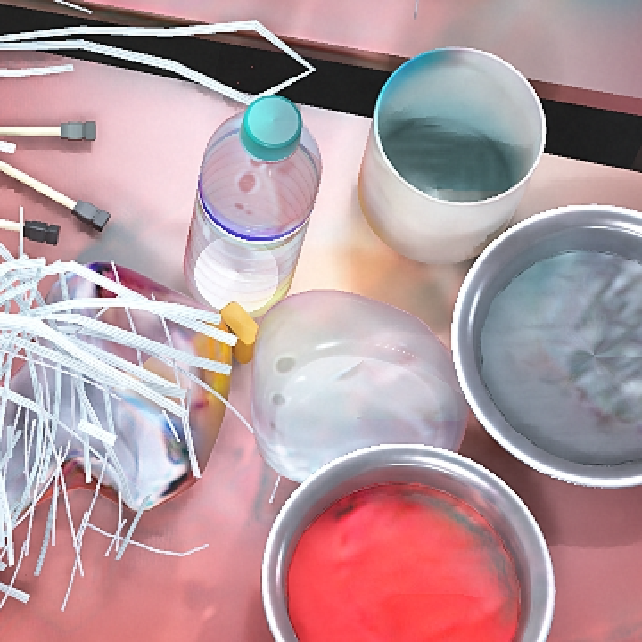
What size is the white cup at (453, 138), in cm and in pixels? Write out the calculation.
Actual size ~ 13.2 cm
Opposite edges: (397, 251), (495, 55)
Size in the image = sqrt((495 - 397)**2 + (251 - 55)**2) = 219 px
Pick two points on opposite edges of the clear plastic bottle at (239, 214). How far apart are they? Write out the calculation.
Actual size ~ 6.4 cm
Opposite edges: (194, 203), (306, 230)
Size in the image = sqrt((306 - 194)**2 + (230 - 203)**2) = 115 px
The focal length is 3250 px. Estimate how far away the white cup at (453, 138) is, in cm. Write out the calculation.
Distance from the camera = focal length * actual size / size in the image = 3250 * 13.2 / 219 = 195.9 cm
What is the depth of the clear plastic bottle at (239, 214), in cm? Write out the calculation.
Distance from the camera = focal length * actual size / size in the image = 3250 * 6.4 / 115 = 180.9 cm
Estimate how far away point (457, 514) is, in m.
1.86
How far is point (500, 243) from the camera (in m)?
1.89
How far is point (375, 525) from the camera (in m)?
1.85
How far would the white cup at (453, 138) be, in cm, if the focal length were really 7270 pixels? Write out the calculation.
Distance from the camera = focal length * actual size / size in the image = 7270 * 13.2 / 219 = 438.2 cm
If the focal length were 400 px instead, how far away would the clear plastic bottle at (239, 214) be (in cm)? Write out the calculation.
Distance from the camera = focal length * actual size / size in the image = 400 * 6.4 / 115 = 22.3 cm
